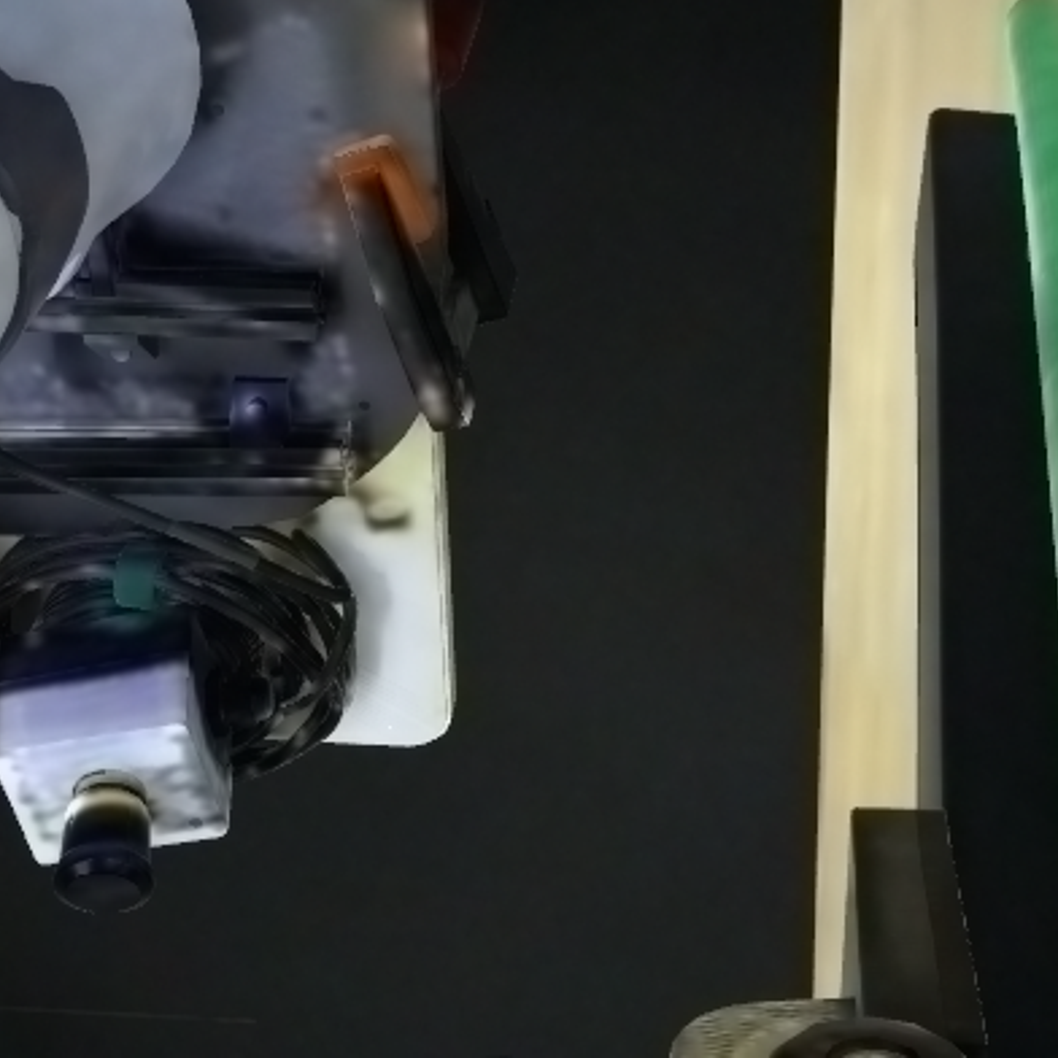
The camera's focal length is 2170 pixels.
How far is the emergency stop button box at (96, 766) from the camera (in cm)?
88.5
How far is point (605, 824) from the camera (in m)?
1.969
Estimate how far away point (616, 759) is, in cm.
192.8
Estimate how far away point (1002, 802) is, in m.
0.225
